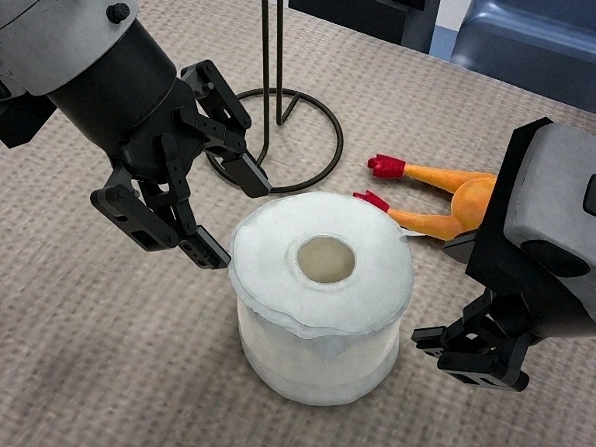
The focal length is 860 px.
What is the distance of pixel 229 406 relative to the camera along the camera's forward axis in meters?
0.636

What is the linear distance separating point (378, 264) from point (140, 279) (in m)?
0.211

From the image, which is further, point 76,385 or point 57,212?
point 57,212

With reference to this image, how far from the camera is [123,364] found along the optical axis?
65.3cm

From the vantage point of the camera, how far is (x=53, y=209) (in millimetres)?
736

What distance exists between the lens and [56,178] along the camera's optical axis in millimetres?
756

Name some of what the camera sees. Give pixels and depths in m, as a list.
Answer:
- white paper towel roll [298,248]: 0.601 m
- black paper towel holder [242,95]: 0.819 m

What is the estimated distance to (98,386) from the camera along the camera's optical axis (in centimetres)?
64.1

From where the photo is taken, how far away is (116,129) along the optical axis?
0.532m

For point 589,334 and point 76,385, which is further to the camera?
point 76,385

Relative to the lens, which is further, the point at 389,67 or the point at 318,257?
the point at 389,67

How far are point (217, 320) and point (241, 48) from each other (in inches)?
12.39

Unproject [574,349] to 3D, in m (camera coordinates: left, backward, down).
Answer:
(-0.218, -0.676, 0.099)

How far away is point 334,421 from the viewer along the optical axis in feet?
2.074

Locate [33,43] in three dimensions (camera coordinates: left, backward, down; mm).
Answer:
(151, -491, -103)

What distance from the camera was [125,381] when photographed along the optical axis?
0.644 metres

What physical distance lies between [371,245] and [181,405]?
185mm

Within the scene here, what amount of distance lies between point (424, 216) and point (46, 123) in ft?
1.172
